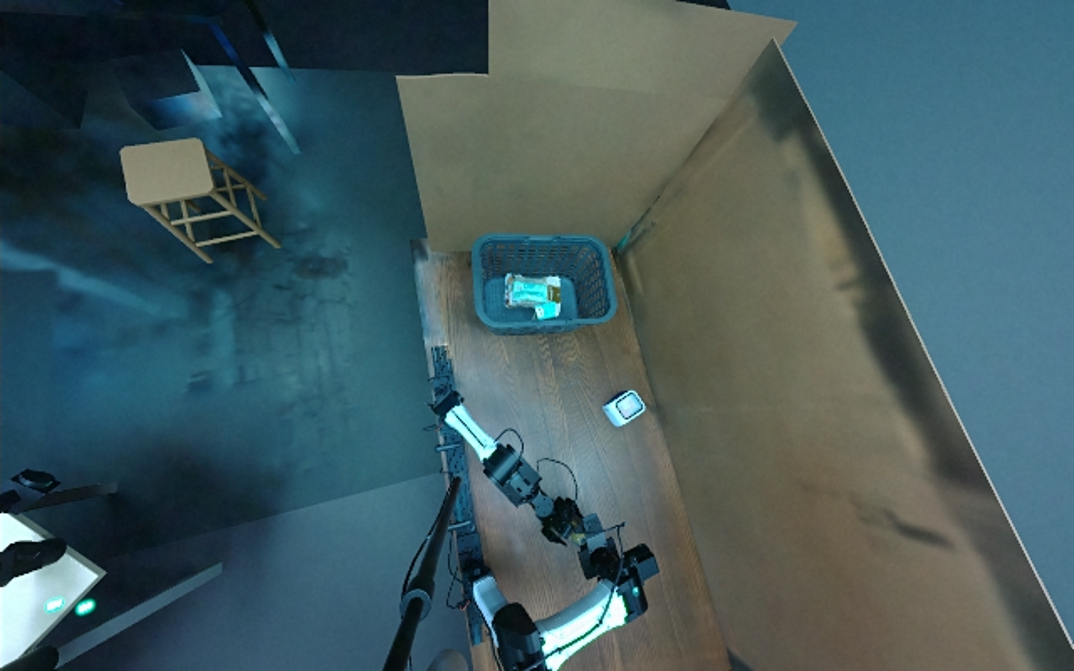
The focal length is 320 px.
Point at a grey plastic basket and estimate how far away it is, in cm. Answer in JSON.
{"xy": [509, 326], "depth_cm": 90.5}
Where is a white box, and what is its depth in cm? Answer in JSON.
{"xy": [620, 411], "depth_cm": 113.3}
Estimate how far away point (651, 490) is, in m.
1.15
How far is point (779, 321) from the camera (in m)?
0.70
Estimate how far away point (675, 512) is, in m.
1.15
